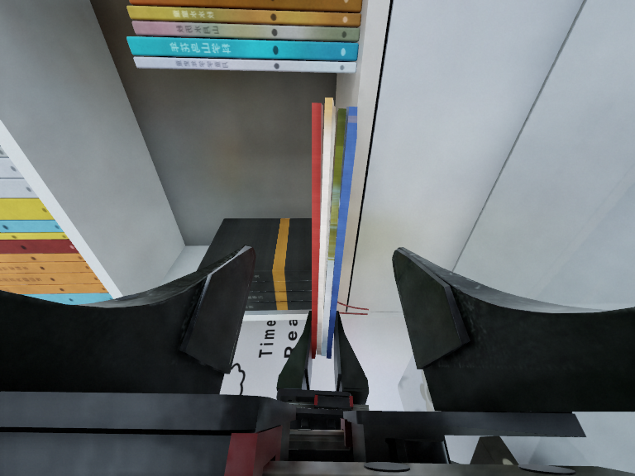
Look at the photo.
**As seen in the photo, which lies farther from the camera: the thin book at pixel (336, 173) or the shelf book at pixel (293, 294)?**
shelf book

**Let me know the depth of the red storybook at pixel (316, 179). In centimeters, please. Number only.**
15.9

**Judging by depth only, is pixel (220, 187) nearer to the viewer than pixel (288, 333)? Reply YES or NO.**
YES

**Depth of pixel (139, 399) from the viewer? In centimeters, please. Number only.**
2.5

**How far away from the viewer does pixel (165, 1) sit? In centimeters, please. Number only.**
21.6

